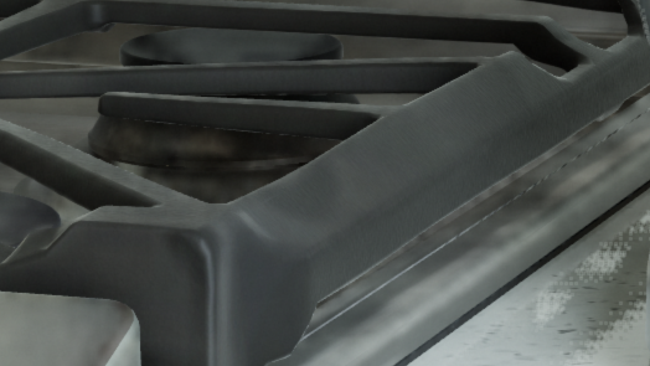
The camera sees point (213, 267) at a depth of 30 in.
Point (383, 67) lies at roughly 37 in from the camera.
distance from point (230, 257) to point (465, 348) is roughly 4 in
